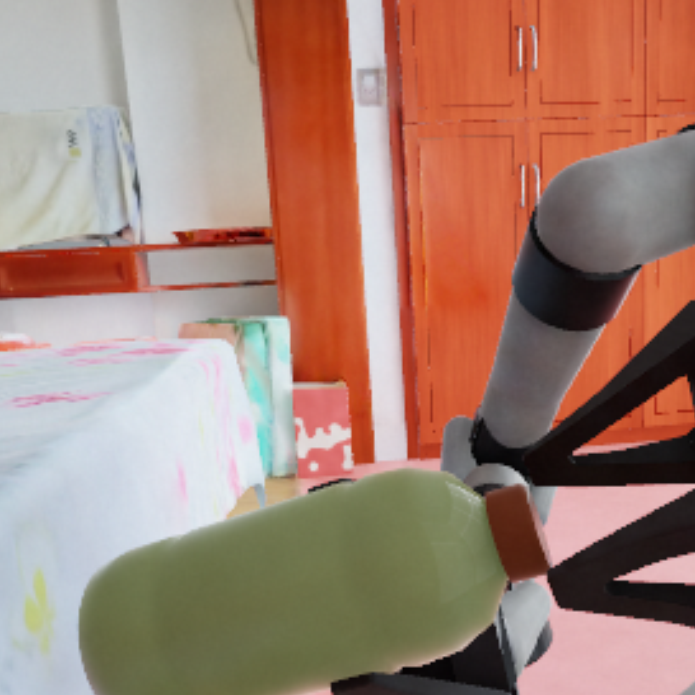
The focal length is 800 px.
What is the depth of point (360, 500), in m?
0.245
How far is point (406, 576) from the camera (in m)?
0.232
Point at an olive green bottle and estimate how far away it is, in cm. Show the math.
Position in the image: (227, 630)
Edge pixels: (81, 660), (493, 541)
Span in the image = sqrt((493 - 81)^2 + (660 - 541)^2) = 429 px
Actual span: about 13.5 cm
Depth = focal length * actual span / span in the image = 800 * 13.5 / 429 = 25.2 cm
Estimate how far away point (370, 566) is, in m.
0.233
